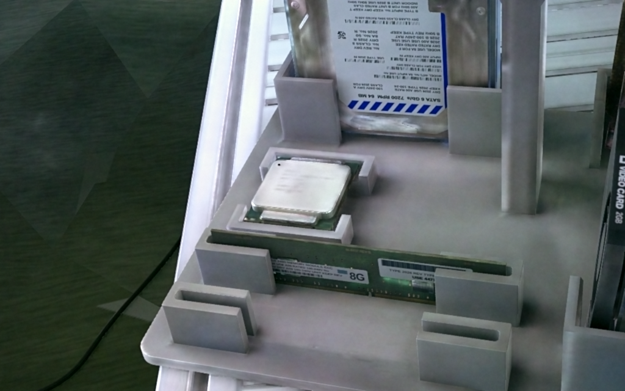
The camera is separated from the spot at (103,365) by 1556 mm.
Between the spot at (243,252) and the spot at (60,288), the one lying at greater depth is the spot at (60,288).
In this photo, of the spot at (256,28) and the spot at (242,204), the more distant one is the spot at (256,28).
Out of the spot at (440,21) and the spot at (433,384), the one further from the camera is the spot at (440,21).
